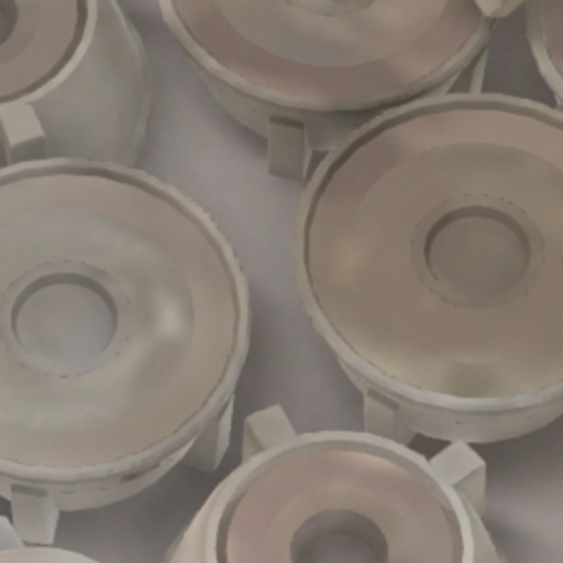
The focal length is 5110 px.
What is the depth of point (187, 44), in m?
0.54
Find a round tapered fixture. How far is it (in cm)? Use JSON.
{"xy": [430, 296], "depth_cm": 52.9}
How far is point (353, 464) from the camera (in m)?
0.52
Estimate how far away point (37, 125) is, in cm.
53.8
